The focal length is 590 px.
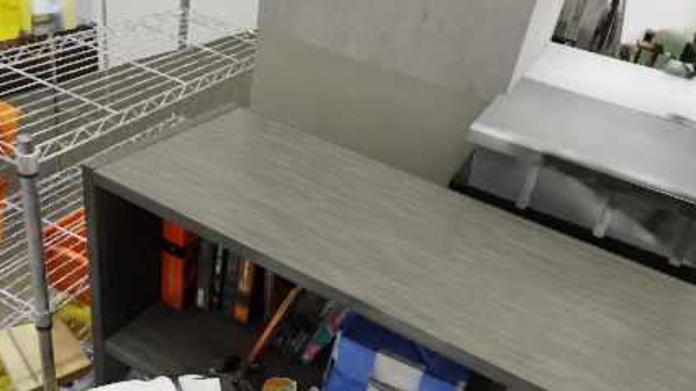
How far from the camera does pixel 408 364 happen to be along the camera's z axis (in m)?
0.898

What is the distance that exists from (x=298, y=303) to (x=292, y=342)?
0.089 metres

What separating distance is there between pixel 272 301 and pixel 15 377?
2.323 ft

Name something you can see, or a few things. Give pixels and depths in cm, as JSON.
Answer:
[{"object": "dark grey book", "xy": [226, 305], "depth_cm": 115.9}]

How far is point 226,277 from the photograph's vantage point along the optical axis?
3.703ft

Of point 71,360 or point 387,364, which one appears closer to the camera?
point 387,364

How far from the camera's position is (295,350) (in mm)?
1084

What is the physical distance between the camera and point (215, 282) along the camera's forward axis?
3.727 ft

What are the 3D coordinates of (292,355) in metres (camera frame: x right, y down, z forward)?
(-0.104, 0.300, 1.093)

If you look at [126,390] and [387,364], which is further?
[387,364]

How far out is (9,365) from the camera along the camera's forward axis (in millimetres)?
1374

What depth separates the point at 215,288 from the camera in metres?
1.143

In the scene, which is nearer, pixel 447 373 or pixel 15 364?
pixel 447 373

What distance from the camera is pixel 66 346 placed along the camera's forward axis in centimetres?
145.6

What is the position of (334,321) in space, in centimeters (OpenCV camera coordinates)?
(-2.3, 22.0, 102.4)

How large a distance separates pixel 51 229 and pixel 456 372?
3.963 ft

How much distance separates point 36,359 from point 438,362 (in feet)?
3.365

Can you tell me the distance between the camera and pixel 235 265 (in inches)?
43.53
